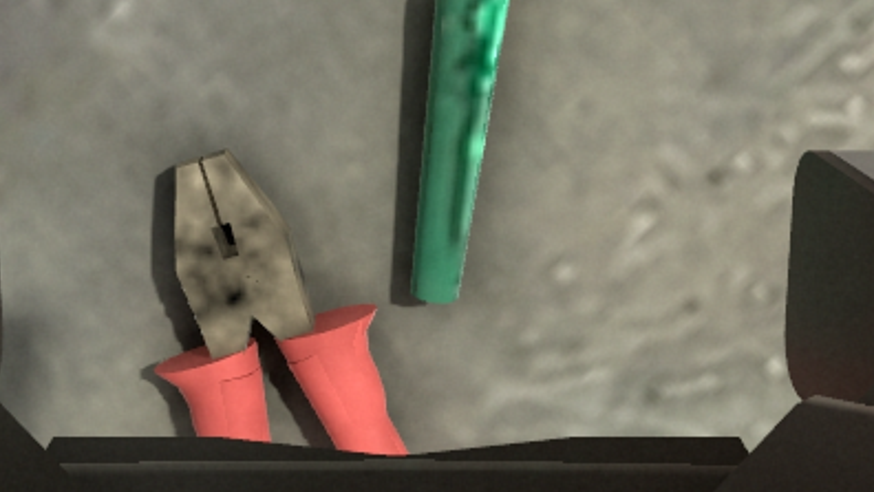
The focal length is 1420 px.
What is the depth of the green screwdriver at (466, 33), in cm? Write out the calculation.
True size ~ 1.5 cm
Opposite edges: (432, 28), (502, 40)
Apparent size = sqrt((502 - 432)**2 + (40 - 28)**2) = 71 px
Distance = focal length * true size / apparent size = 1420 * 1.5 / 71 = 30.0 cm
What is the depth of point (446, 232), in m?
0.313
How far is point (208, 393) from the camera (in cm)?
32.2
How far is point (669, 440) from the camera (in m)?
0.064
